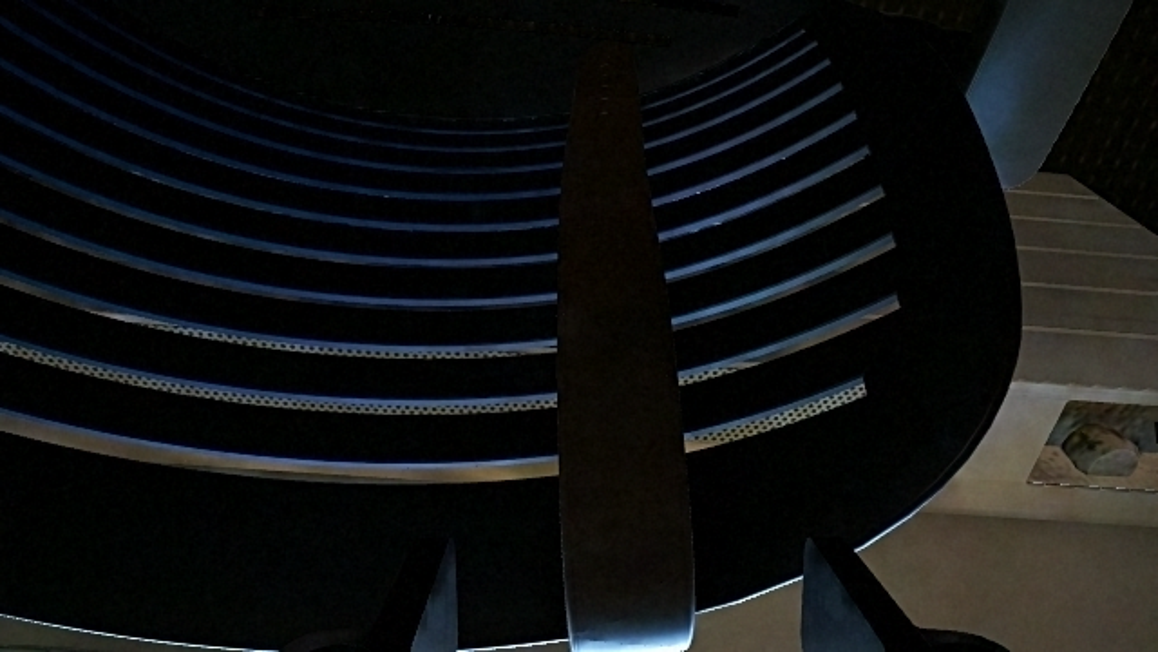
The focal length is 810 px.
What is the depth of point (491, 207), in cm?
37.5
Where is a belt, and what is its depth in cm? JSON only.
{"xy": [614, 221], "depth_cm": 30.6}
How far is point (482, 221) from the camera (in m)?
0.367
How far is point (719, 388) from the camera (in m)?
0.275
